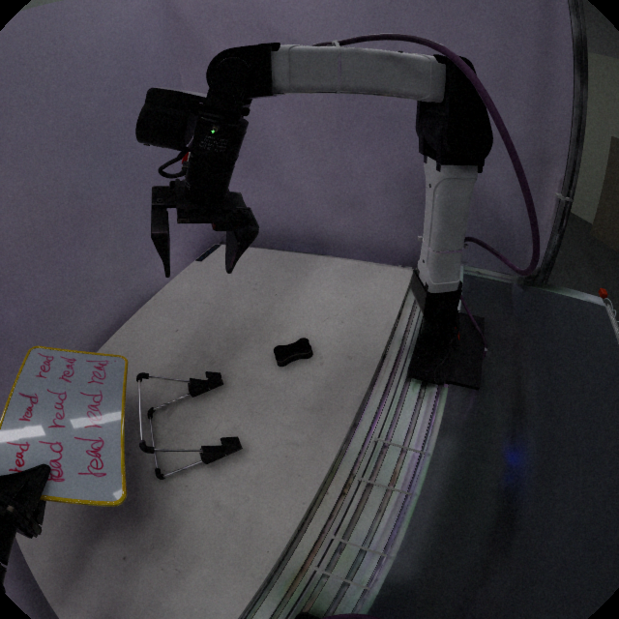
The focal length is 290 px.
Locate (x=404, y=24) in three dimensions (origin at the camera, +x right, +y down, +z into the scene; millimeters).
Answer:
(199, -595, 363)

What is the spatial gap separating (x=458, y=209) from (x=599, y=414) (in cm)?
47.3

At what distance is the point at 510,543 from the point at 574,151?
2.352ft

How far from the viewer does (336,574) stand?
0.860ft

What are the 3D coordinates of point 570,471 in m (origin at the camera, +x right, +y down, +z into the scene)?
(0.415, 0.258, 0.268)

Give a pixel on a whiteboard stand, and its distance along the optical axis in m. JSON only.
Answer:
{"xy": [224, 451], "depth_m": 0.404}

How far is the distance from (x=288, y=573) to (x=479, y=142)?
0.591 meters

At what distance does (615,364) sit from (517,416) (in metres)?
0.327

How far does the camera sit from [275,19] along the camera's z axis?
1.470ft

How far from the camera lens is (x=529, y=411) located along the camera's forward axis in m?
0.369

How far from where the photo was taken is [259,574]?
266 millimetres

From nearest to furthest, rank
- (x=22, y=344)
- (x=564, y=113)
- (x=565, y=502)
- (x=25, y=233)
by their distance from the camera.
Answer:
(x=565, y=502) → (x=564, y=113) → (x=25, y=233) → (x=22, y=344)

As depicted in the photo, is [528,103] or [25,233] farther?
[25,233]

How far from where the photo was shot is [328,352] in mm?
550

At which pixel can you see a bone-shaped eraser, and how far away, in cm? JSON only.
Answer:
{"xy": [300, 350], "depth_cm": 53.9}

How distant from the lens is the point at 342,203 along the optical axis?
75.9 cm

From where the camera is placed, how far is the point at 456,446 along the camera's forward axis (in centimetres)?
36.6

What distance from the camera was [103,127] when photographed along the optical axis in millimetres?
523

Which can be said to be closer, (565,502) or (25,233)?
(565,502)
